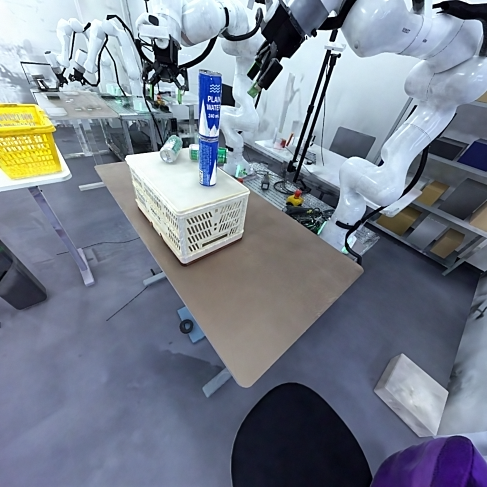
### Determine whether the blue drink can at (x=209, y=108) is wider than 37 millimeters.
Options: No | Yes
Yes

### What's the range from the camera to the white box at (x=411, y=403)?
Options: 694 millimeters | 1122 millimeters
1122 millimeters

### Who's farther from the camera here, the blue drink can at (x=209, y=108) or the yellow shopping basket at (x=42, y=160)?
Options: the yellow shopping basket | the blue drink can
the yellow shopping basket

